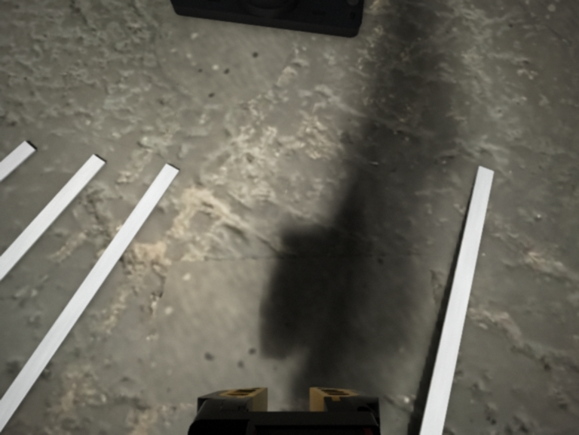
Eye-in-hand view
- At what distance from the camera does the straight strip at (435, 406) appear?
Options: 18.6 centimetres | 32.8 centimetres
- 18.6 centimetres
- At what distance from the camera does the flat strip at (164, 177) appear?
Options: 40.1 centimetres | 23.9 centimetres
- 23.9 centimetres
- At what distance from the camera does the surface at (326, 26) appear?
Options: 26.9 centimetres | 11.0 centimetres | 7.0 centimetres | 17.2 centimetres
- 26.9 centimetres
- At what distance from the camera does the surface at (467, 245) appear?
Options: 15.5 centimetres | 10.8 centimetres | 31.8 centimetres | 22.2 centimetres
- 22.2 centimetres
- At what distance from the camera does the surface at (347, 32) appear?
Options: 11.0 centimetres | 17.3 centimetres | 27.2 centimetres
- 27.2 centimetres
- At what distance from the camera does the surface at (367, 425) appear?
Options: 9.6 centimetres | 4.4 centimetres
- 9.6 centimetres
